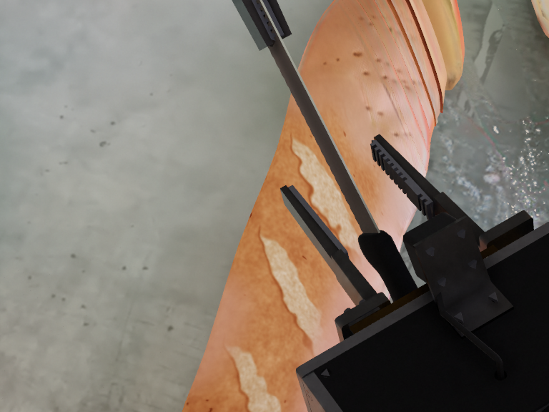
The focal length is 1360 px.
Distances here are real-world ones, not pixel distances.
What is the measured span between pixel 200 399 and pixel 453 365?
0.265m

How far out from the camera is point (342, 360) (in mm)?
587

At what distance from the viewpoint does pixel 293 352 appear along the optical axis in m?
0.814

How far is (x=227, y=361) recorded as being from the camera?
32.03 inches

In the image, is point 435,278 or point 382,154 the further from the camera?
point 382,154

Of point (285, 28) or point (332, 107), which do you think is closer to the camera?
point (285, 28)

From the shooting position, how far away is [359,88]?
90.9 centimetres

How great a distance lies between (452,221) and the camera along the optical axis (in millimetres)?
587

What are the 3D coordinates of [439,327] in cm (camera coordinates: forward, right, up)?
(58.9, 7.2, -5.3)

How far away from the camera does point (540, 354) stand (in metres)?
0.570

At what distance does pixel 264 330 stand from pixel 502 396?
27.7 centimetres

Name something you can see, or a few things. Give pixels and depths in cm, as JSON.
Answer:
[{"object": "black handled bread knife", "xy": [373, 248], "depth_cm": 67.9}]

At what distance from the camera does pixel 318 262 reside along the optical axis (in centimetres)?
84.3

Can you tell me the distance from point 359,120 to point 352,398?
0.354 m

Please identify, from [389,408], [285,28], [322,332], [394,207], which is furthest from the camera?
[394,207]

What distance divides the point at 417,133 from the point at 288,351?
0.188 m

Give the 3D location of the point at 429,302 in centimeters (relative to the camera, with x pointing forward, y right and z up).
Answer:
(59.9, 6.8, -4.2)

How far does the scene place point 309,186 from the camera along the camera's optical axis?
2.846ft
